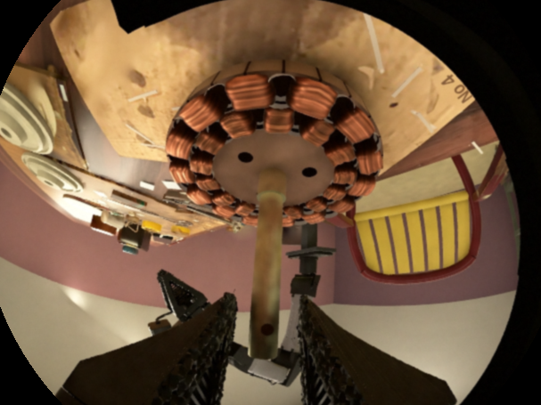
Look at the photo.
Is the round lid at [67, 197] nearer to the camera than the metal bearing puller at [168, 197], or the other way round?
The metal bearing puller
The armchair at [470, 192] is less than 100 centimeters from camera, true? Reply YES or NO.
YES
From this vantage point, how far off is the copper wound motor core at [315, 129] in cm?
8.5 centimeters
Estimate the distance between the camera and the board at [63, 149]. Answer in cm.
13.8 centimeters
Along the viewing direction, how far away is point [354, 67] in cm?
7.4 centimeters
